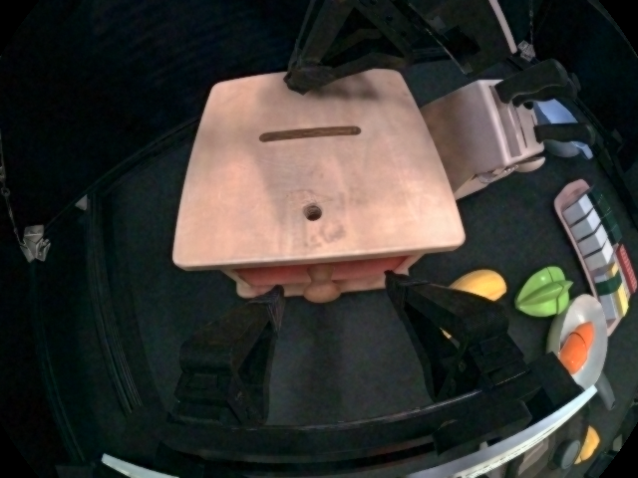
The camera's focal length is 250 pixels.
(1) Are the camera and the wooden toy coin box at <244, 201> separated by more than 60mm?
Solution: Yes.
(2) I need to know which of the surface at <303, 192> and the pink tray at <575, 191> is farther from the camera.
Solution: pink tray at <575, 191>
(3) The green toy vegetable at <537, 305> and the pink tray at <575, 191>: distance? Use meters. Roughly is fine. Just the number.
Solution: 0.24
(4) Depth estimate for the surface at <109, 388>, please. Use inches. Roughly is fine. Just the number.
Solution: 7
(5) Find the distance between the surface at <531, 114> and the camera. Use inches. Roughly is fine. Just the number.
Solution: 5
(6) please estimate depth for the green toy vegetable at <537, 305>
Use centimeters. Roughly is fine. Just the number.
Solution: 17
